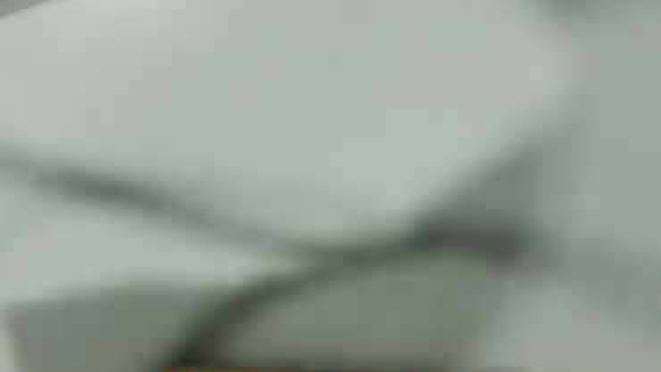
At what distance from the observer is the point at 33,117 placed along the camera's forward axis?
0.10 m

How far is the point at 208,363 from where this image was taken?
0.12 m

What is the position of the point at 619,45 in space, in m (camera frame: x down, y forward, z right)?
(-0.020, 0.095, 0.040)

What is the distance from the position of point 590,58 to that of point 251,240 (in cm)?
5.8

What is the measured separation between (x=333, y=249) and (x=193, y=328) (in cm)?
2.9

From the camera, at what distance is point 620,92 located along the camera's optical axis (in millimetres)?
99

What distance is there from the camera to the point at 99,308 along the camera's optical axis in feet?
0.38

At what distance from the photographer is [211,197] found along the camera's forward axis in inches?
4.14

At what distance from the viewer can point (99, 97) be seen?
9.7 cm

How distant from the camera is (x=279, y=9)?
0.09 m

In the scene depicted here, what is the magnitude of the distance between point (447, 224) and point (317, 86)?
3.1cm

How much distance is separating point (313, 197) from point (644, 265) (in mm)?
56

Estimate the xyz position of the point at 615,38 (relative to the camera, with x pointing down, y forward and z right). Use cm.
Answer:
(-2.1, 9.5, 4.0)

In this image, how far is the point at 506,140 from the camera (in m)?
0.10

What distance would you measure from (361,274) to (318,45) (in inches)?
1.56

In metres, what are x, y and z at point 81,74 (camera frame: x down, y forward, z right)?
(-0.016, 0.095, -0.035)

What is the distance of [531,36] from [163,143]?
0.06 meters

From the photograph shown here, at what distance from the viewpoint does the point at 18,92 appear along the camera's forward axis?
0.10 metres
